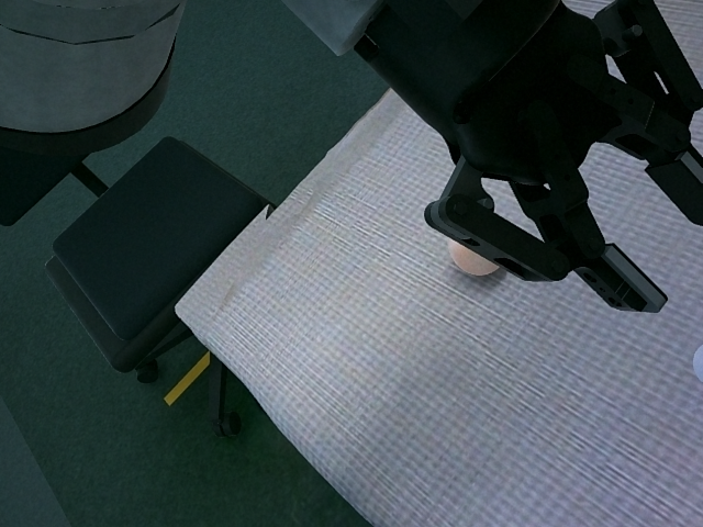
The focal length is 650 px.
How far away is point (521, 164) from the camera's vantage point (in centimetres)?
26.1

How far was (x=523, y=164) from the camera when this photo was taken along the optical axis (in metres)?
0.261

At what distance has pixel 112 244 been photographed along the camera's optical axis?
4.900ft

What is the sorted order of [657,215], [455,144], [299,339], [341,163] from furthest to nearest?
[341,163]
[299,339]
[657,215]
[455,144]

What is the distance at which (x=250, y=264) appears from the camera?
0.824 m

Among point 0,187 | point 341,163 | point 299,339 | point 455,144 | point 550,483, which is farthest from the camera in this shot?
point 0,187

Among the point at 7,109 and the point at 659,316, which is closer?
the point at 7,109

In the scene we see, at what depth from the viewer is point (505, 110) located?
259 mm

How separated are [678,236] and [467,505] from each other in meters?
0.317

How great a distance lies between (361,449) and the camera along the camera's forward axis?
0.618m

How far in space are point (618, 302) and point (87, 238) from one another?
1.472 meters

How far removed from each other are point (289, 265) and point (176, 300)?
64.6 centimetres

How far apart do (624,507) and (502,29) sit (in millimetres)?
414

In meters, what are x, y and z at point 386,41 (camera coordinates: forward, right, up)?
(0.246, 0.013, 0.085)

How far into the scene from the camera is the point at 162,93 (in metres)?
0.299

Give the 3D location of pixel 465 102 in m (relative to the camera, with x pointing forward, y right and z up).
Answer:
(0.257, 0.045, 0.064)

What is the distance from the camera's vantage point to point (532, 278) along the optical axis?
0.274 m

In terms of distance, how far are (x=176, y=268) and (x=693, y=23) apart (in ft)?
3.340

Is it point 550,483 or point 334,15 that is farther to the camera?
point 550,483

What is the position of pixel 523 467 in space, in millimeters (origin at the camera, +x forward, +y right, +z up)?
(548, 146, -173)

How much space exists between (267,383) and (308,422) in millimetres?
75

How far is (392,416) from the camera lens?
0.624 m

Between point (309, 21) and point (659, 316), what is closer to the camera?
point (309, 21)
